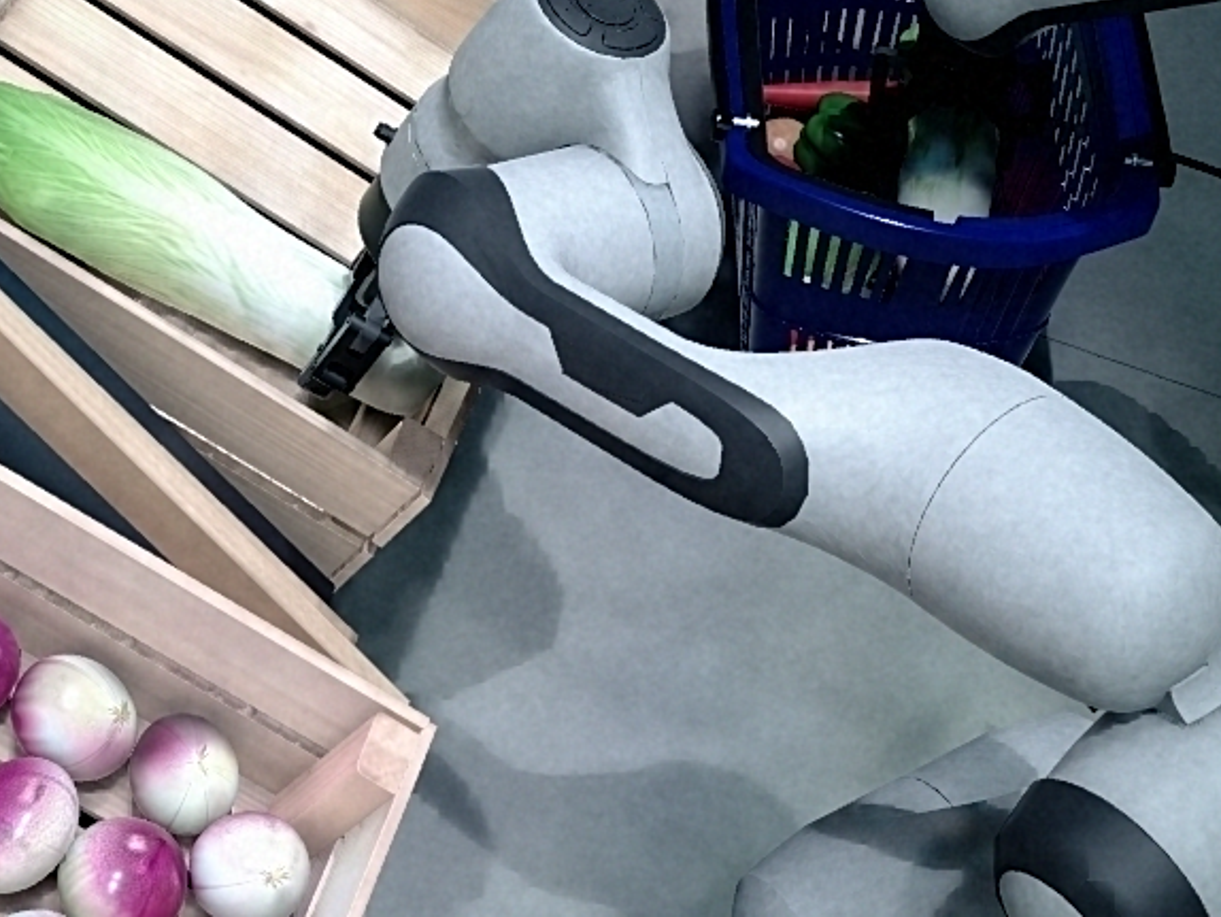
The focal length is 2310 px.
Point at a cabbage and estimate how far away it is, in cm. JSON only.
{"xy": [145, 220], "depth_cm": 131.3}
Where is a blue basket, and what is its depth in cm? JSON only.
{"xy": [1009, 256], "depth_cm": 161.2}
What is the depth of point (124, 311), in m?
1.192
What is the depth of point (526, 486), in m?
1.868
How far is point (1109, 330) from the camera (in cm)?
202.2
